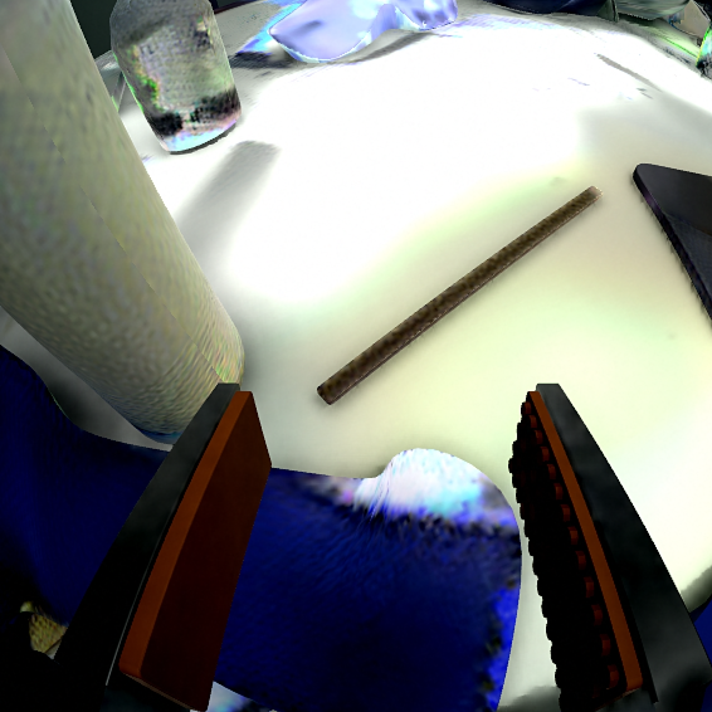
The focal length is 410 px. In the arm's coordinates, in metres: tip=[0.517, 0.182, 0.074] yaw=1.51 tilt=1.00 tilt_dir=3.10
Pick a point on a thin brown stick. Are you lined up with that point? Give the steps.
Thin brown stick: at (396, 344)
Going straight down, the gripper lands at: (400, 479)
Error right in the image ≈ -0.003 m
Error up in the image ≈ 0.062 m
Image right, in the arm's axes = (cos(yaw), sin(yaw)) = (cos(1.51), sin(1.51)) = (0.061, 0.998)
Image up, in the arm's axes = (-sin(yaw), cos(yaw)) = (-0.998, 0.061)
Move = error right · image right + error up · image up = -0.003 · (0.061, 0.998) + 0.062 · (-0.998, 0.061) = (-0.062, 0.001) m
Target = tip + move = (0.517, 0.182) + (-0.062, 0.001) = (0.455, 0.183) m
Distance to move = √((-0.062)² + 0.001²) = 0.062 m
Lined up (within 0.02 m)? 0.062 ≥ 0.02, so no
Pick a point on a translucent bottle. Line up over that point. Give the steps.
Translucent bottle: at (164, 49)
Going straight down, the gripper lands at: (400, 479)
Error right in the image ≈ -0.160 m
Error up in the image ≈ 0.253 m
Image right, in the arm's axes = (cos(yaw), sin(yaw)) = (cos(1.51), sin(1.51)) = (0.061, 0.998)
Image up, in the arm's axes = (-sin(yaw), cos(yaw)) = (-0.998, 0.061)
Move = error right · image right + error up · image up = -0.160 · (0.061, 0.998) + 0.253 · (-0.998, 0.061) = (-0.262, -0.144) m
Target = tip + move = (0.517, 0.182) + (-0.262, -0.144) = (0.255, 0.038) m
Distance to move = √((-0.262)² + (-0.144)²) = 0.299 m
Lined up to begin with (within 0.02 m)? 0.299 ≥ 0.02, so no
